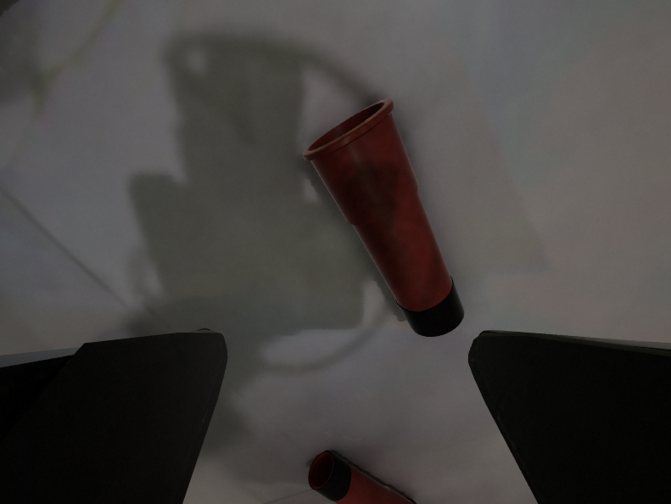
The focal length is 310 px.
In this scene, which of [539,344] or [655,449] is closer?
[655,449]

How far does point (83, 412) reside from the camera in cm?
3.5

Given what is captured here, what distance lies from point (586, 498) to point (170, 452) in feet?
0.247

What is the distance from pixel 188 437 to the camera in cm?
6.3

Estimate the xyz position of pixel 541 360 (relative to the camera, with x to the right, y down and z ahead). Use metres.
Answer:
(0.041, 0.022, 0.064)

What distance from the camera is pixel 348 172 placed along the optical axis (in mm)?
140

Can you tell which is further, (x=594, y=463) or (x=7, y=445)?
(x=594, y=463)

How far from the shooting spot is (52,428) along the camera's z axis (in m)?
0.031

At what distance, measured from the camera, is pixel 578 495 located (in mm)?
54

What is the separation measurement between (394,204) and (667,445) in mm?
118

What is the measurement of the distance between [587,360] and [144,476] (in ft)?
0.251

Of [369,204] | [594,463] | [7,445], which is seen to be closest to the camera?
[7,445]

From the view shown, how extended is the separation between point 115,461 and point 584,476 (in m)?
0.076

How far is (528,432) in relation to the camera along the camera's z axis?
0.220 ft

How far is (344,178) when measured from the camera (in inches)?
5.61

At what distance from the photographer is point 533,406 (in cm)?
6.6

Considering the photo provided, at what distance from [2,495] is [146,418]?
0.076 feet

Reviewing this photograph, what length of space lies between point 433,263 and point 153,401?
0.146 meters

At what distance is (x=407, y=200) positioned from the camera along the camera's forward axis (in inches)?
5.92

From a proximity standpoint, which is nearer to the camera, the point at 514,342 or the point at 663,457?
the point at 663,457

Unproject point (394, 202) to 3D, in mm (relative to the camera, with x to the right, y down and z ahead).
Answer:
(26, -22, 148)

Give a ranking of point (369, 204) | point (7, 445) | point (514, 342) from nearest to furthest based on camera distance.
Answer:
point (7, 445), point (514, 342), point (369, 204)

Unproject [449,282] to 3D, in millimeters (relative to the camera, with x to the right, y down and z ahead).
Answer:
(64, 18, 181)
